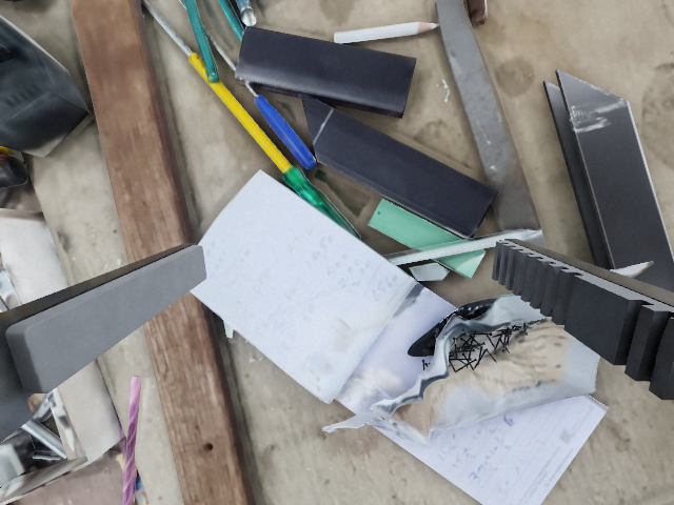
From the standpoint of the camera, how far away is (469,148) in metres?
0.23

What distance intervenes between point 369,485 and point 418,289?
156mm

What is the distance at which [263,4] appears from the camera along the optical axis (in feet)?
0.78

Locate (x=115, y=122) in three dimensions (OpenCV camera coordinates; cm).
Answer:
(-17.2, -10.1, 22.8)

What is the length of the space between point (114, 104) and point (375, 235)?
226mm

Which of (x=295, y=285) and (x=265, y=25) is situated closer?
(x=295, y=285)

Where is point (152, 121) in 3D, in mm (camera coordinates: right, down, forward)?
(-142, -101, 227)

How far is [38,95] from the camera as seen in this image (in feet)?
0.68

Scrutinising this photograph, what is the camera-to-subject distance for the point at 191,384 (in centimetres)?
22.2

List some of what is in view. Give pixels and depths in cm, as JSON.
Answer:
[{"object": "crumpled torn packet", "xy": [549, 368], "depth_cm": 19.4}, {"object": "flat grey metal strip", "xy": [509, 170], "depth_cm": 21.7}, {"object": "long wooden batten", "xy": [132, 129], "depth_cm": 22.7}, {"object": "white pencil", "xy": [379, 29], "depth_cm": 22.2}]

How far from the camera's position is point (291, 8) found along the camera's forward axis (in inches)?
9.24

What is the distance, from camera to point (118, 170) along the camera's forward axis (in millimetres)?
227

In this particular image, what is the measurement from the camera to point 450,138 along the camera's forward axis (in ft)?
0.74

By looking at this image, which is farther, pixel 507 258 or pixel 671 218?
pixel 671 218

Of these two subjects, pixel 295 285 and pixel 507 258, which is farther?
pixel 295 285

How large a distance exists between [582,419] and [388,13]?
0.33 m

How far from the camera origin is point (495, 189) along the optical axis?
208 millimetres

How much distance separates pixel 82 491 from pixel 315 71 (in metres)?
0.39
